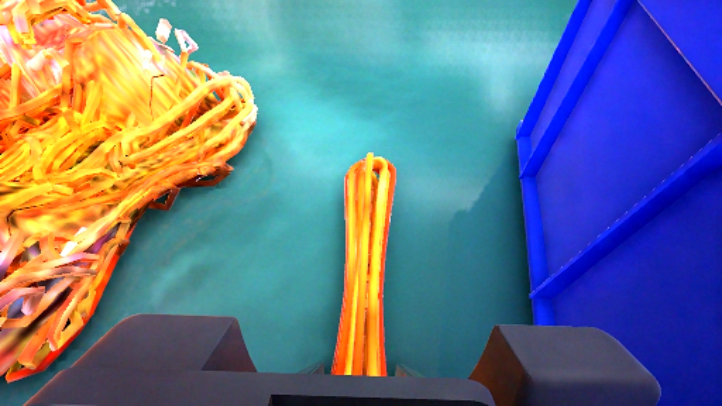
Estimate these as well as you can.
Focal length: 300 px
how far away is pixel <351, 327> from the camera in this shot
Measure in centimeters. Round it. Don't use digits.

fourteen centimetres

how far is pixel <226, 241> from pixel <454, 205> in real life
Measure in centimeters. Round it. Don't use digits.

sixteen centimetres

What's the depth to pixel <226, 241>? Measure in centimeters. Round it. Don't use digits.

nineteen centimetres

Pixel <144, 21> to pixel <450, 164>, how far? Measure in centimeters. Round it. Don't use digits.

forty-two centimetres

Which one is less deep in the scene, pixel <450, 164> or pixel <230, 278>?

pixel <230, 278>

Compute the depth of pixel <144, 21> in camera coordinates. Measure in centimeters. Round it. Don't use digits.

thirty-eight centimetres

